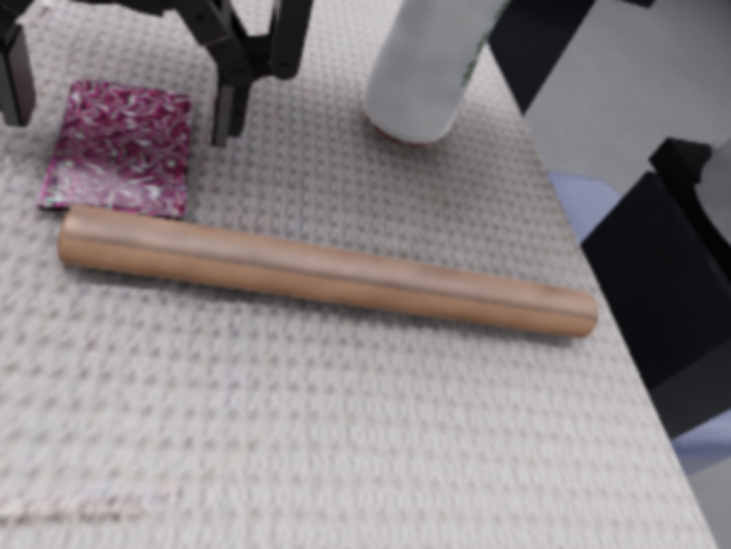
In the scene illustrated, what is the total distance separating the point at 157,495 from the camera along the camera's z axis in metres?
0.19

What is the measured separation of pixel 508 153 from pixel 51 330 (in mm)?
286

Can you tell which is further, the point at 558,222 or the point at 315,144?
the point at 558,222

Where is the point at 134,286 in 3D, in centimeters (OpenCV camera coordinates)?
(-9.5, 0.3, 23.0)

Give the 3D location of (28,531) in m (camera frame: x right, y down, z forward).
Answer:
(-0.100, 0.075, 0.177)

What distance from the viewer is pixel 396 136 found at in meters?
0.32

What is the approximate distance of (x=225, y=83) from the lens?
22.3 cm

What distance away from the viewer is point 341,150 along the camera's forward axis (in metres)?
0.31

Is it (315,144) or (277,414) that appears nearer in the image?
(277,414)

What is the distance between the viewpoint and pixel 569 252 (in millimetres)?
320

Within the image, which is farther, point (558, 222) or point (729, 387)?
point (729, 387)

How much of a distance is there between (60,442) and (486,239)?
220 mm

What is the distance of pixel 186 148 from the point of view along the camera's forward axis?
0.27 meters

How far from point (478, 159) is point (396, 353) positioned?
16.5 cm

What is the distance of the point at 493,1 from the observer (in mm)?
251

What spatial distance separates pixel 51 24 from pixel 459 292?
28.0 cm

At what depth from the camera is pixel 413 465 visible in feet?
0.72

